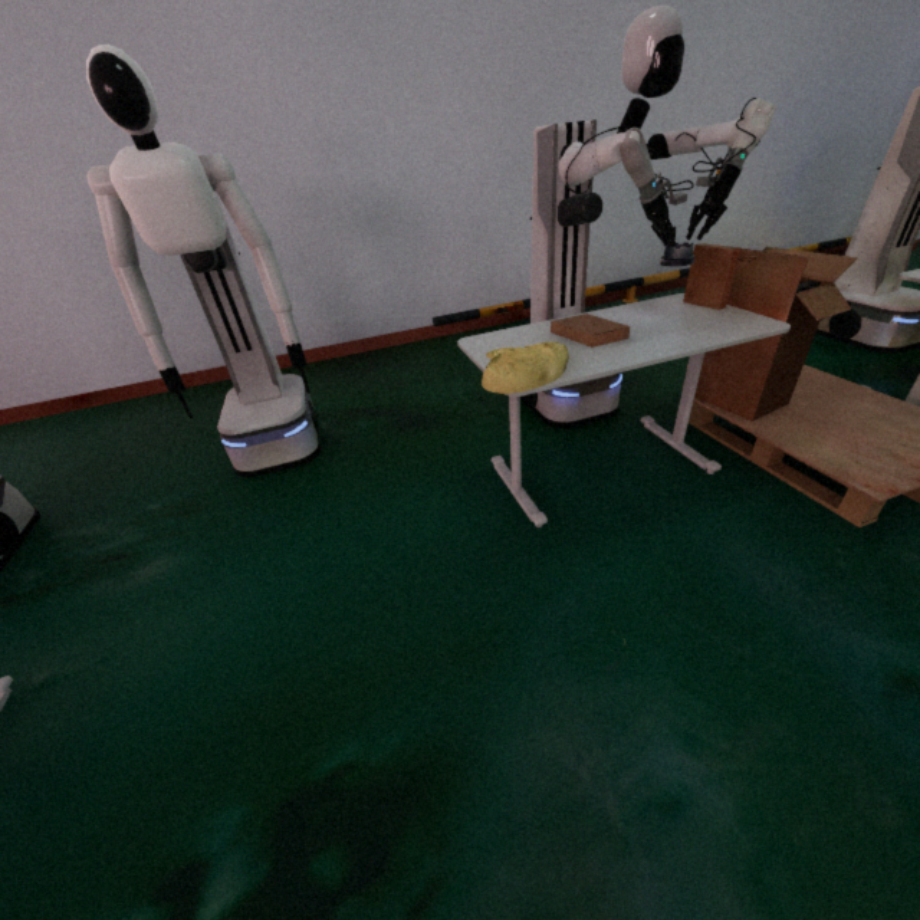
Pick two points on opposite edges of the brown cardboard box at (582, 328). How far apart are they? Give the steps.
Actual size ≈ 28.2 cm
Endpoints: (556, 320), (622, 340)
Size in the image = √((622 - 556)² + (340 - 320)²) = 69 px
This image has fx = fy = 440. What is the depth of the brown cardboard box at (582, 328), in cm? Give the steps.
Distance from the camera = focal length · actual size / size in the image = 440 · 28.2 / 69 = 179.8 cm
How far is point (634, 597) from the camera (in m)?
1.573
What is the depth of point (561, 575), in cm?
168.1
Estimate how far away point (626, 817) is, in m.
1.070
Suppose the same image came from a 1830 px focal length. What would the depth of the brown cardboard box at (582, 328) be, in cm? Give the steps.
Distance from the camera = focal length · actual size / size in the image = 1830 · 28.2 / 69 = 747.9 cm
